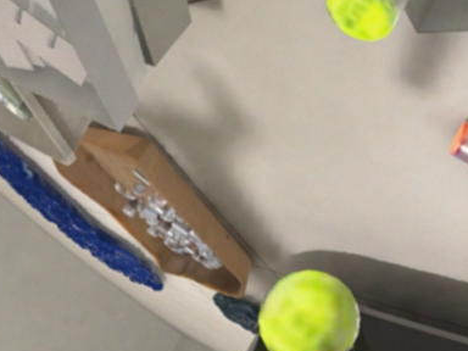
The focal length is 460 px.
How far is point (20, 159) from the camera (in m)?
0.875
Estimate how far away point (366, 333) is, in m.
0.386
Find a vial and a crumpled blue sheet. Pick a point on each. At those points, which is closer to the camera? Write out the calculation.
Vial: at (316, 310), depth: about 8.7 cm
Crumpled blue sheet: at (66, 213), depth: about 96.8 cm
Depths: 8.7 < 96.8
Answer: vial
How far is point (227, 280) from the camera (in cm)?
69.1
